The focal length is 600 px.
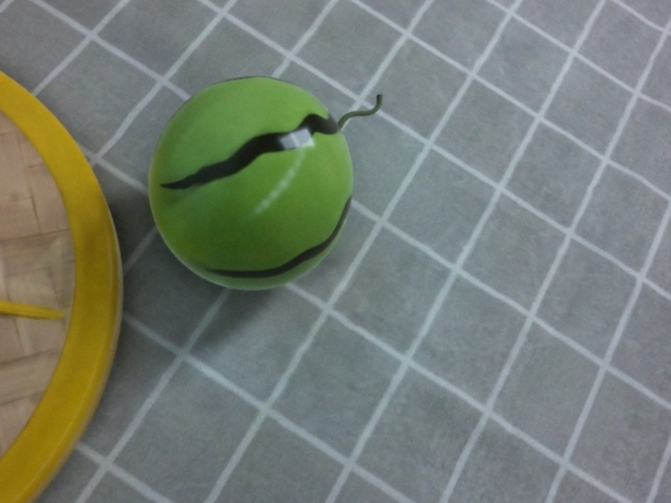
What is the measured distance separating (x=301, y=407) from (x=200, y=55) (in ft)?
0.537

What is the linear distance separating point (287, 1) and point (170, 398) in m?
0.195

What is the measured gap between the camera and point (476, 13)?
315mm

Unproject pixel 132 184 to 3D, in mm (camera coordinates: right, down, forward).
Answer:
(-85, -28, 245)

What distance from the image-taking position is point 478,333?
0.258m

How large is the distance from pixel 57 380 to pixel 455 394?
15.2 centimetres

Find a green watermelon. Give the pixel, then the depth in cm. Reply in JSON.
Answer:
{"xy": [286, 164], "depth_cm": 18.3}

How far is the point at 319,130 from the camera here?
194mm

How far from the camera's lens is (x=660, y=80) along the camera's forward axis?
32.8 centimetres

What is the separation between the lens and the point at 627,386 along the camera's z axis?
0.266m

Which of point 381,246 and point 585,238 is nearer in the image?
point 381,246

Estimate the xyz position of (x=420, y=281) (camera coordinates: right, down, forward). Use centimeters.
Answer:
(3.7, 1.3, 26.1)

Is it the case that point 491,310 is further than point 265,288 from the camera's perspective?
Yes

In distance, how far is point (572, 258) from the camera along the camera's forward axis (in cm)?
28.1

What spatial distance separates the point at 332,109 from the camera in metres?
0.278

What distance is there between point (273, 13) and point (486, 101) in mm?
112

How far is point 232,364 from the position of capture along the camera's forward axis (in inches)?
9.08

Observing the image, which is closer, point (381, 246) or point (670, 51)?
point (381, 246)
